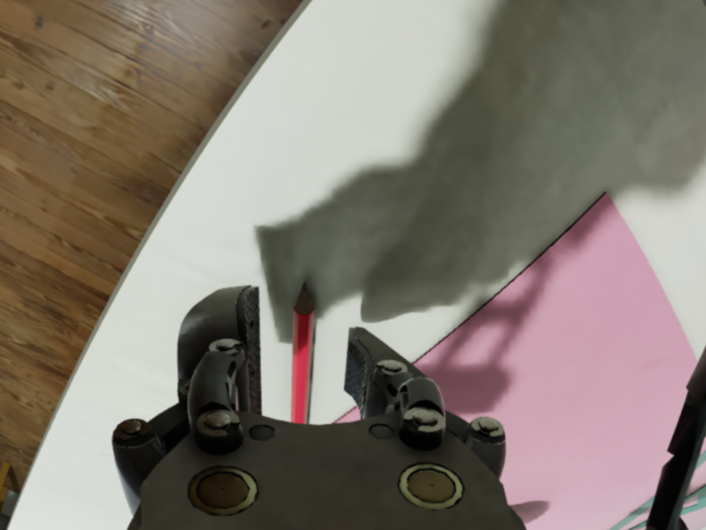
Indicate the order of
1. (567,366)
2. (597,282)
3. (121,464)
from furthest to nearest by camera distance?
(567,366) → (597,282) → (121,464)

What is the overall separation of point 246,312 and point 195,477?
0.066 metres

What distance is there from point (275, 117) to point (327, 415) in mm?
163

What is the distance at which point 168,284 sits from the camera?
16.7 centimetres

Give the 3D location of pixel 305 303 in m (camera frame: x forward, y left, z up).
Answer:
(0.173, 0.019, -0.015)

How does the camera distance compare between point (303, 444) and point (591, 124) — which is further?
point (591, 124)

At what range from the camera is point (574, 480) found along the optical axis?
0.345 meters

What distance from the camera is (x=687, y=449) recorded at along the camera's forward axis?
49 mm

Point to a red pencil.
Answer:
[302, 384]

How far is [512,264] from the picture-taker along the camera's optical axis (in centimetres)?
18.3

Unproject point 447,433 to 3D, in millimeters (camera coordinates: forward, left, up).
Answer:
(92, -22, -37)

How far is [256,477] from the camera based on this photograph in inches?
2.90

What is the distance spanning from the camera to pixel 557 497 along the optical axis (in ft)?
1.200

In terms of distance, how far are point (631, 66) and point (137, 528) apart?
0.657 ft

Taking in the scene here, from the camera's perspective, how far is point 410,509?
69mm

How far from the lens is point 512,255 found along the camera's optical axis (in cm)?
18.0

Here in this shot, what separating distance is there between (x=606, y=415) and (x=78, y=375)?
1.129 ft

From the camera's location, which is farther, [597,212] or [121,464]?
[597,212]
